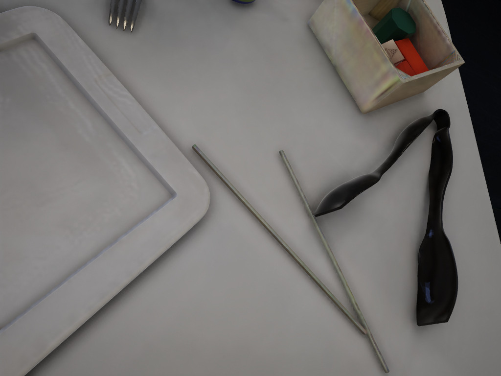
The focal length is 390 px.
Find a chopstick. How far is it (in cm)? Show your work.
Location: (336, 268)
Edge pixels: (280, 150), (387, 372)
Apparent span = sqrt((387 - 280)^2 + (372 - 150)^2) = 246 px
Physical span: about 21.9 cm
Distance from the camera = focal length * physical span / apparent span = 390 * 21.9 / 246 = 34.7 cm
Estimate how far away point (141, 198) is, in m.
0.291
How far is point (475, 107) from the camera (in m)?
1.964
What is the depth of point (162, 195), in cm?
29.8
